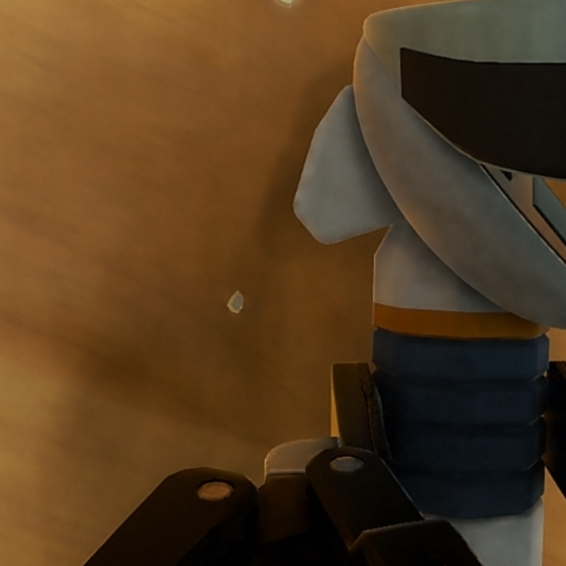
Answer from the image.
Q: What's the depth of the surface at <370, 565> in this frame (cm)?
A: 9.5 cm
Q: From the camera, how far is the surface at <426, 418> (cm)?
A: 15.4 cm
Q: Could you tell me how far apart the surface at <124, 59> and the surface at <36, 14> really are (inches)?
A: 0.8 in
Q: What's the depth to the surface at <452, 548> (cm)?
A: 9.6 cm
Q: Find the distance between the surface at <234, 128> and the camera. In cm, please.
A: 19.7 cm
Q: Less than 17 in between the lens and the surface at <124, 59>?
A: yep
